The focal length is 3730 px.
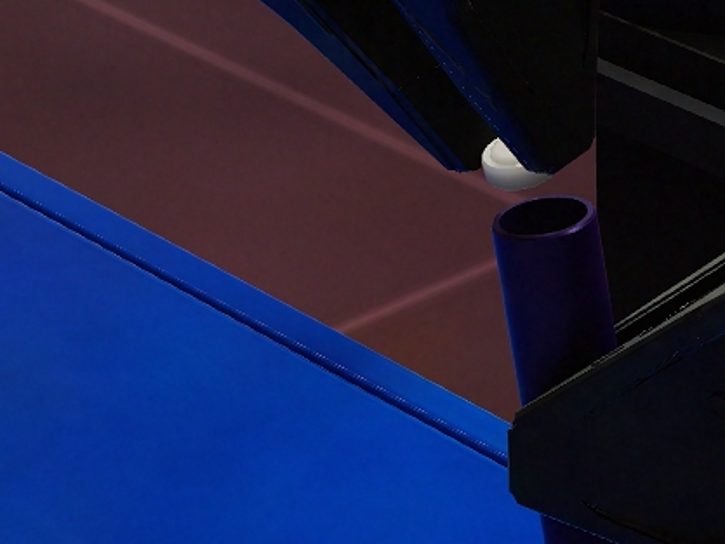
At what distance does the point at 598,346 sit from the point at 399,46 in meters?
0.048

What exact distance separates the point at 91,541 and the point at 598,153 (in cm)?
22.3

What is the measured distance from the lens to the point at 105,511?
2.161 ft

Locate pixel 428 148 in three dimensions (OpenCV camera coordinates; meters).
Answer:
(0.008, -0.015, 0.439)

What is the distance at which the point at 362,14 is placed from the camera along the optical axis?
42.1 centimetres

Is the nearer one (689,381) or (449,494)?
(689,381)

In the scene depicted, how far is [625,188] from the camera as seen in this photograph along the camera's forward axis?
0.832 m

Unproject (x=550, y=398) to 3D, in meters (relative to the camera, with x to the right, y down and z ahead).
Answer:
(0.022, 0.015, 0.446)

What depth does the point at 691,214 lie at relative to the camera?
2.680 feet

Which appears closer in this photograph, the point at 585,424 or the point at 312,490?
the point at 585,424

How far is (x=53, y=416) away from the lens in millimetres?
690

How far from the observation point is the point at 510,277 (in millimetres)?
446

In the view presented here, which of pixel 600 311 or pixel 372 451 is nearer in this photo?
pixel 600 311

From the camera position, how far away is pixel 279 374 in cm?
70.1

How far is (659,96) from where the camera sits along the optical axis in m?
0.778

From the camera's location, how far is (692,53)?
0.772 metres

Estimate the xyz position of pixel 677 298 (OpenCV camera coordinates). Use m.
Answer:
(0.038, 0.003, 0.451)

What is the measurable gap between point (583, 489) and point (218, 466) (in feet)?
0.752

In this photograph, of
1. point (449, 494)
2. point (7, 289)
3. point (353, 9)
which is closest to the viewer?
point (353, 9)

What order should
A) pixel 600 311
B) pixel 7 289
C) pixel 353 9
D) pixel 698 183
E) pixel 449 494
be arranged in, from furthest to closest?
pixel 698 183 > pixel 7 289 > pixel 449 494 > pixel 600 311 > pixel 353 9

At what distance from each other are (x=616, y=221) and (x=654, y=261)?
0.044ft

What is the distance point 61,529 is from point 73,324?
0.252 ft
